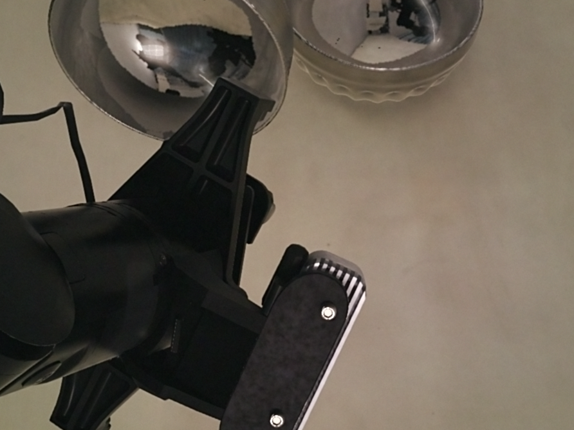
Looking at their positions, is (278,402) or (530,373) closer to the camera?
(278,402)

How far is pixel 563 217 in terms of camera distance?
747 mm

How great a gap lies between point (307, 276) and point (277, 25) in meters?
0.239

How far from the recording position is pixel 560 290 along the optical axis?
28.13 inches

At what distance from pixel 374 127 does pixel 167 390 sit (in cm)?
40.3

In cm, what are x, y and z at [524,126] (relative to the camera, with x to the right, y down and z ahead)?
(16.3, -6.1, 79.0)

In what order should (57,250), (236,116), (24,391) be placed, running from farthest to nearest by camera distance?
1. (24,391)
2. (236,116)
3. (57,250)

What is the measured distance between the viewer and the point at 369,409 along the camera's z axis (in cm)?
66.1

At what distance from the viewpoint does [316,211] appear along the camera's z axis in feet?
2.428

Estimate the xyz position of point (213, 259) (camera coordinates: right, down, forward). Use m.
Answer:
(-0.029, 0.018, 0.446)

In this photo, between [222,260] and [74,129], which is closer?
[74,129]

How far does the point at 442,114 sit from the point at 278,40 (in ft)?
0.726

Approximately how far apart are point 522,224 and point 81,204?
40.0cm

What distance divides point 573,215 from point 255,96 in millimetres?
364

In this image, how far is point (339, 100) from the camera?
0.796 metres

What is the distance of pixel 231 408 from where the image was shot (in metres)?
0.414

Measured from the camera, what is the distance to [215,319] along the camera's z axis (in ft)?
1.350

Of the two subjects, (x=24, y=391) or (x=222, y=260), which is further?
(x=24, y=391)

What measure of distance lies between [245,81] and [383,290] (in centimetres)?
15.4

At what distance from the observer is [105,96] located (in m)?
0.685

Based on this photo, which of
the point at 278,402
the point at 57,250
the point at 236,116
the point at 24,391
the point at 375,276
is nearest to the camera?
the point at 57,250

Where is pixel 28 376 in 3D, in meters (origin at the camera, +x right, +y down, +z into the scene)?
(-0.079, 0.050, 0.350)

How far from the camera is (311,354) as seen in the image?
40.7 centimetres
